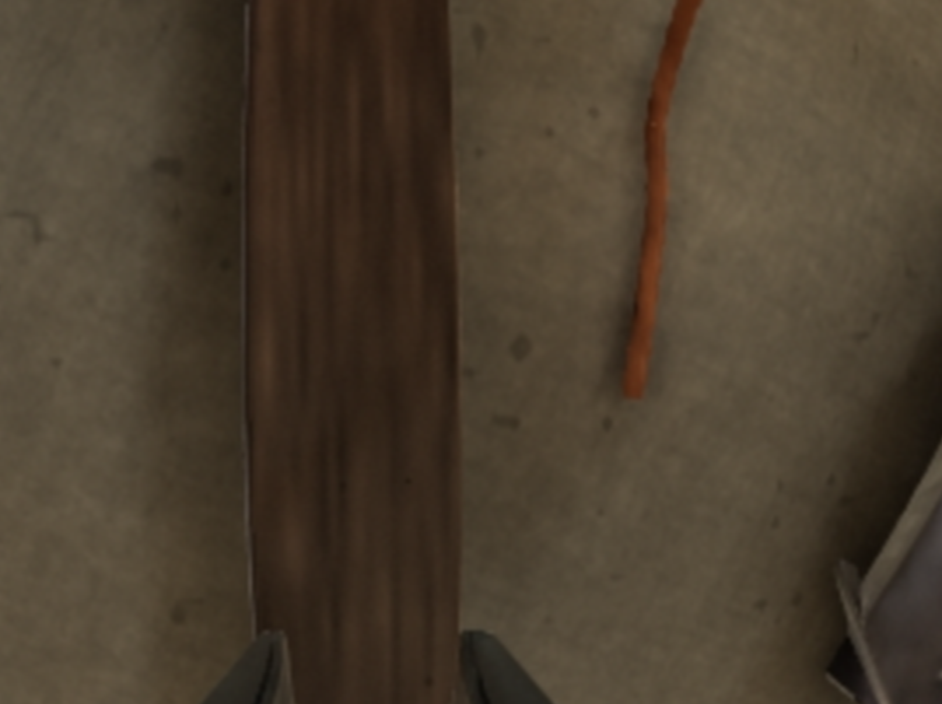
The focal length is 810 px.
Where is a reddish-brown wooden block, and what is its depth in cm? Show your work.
Position in the image: (316, 166)
Opposite edges: (241, 278), (457, 278)
Size in the image = 457 − 241 = 216 px
Actual size ≈ 3.9 cm
Depth = focal length × actual size ÷ size in the image = 810 × 3.9 ÷ 216 = 14.6 cm
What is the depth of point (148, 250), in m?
0.189
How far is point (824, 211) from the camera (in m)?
0.200
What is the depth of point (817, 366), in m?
0.202
